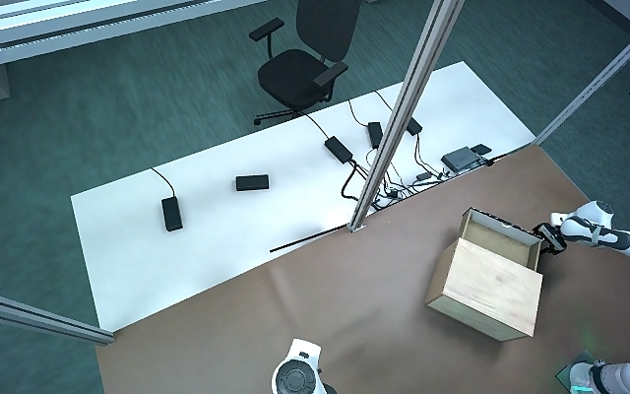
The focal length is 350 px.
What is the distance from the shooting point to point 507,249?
1.53 m

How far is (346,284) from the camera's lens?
1.53m

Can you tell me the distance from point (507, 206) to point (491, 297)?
2.068 feet

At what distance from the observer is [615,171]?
288.1 cm

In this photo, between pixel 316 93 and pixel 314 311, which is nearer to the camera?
pixel 314 311

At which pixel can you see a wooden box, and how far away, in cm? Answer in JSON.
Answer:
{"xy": [499, 265], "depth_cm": 140.0}

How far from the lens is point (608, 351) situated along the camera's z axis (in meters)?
1.48

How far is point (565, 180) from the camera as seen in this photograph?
6.162ft

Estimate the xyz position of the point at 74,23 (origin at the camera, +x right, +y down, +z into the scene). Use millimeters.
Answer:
(-275, -199, 404)

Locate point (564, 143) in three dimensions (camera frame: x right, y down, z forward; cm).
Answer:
(211.2, -45.4, 298.8)

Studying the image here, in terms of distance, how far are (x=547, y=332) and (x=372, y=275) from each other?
0.77 meters

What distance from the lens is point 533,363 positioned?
4.691 ft

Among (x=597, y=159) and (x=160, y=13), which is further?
(x=597, y=159)

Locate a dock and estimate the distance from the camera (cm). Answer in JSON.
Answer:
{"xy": [460, 161], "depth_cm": 187.6}

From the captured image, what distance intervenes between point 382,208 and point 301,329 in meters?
0.69

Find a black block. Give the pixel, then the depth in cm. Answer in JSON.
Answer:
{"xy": [246, 186], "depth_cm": 171.9}

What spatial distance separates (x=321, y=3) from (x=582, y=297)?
7.005 feet

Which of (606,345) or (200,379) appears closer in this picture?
(200,379)

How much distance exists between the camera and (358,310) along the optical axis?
4.861 ft

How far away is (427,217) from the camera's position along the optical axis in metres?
1.72
